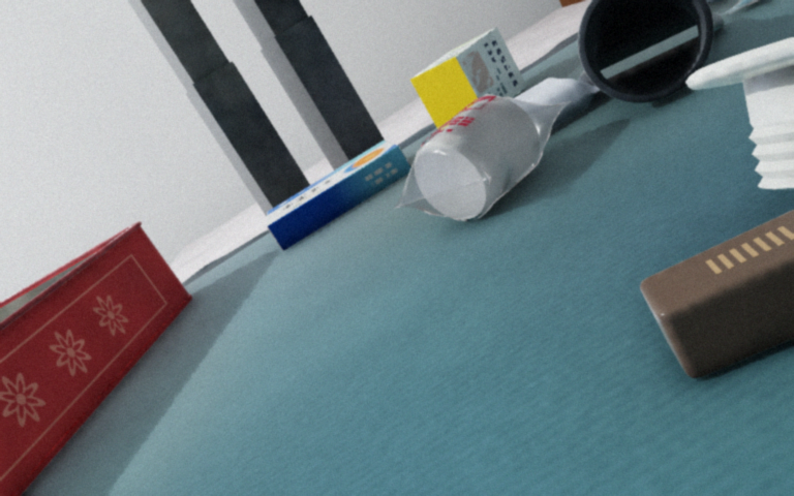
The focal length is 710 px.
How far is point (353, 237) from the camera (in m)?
0.366
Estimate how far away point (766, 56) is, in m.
0.120
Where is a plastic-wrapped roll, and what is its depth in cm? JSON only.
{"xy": [499, 141], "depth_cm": 26.9}
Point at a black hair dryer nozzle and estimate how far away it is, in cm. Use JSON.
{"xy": [623, 33], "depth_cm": 32.1}
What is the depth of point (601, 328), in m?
0.160
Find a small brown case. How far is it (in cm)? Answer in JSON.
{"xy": [707, 307], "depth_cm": 12.1}
